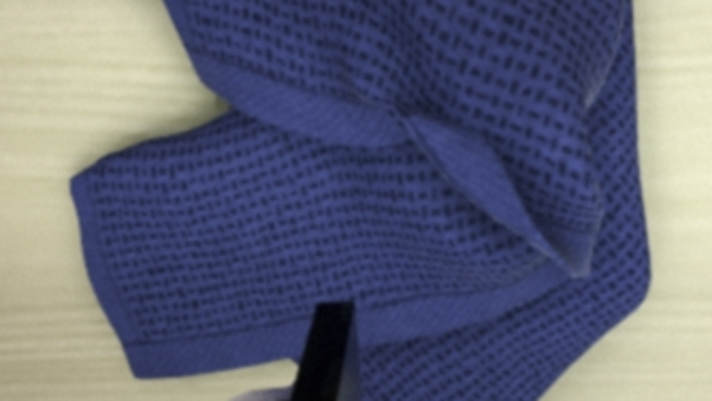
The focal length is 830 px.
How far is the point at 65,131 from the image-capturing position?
285 millimetres

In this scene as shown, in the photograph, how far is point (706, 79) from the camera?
0.263 m

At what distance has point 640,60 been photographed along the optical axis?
10.33 inches

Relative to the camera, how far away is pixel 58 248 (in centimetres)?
29.8

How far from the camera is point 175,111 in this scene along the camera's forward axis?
0.918ft
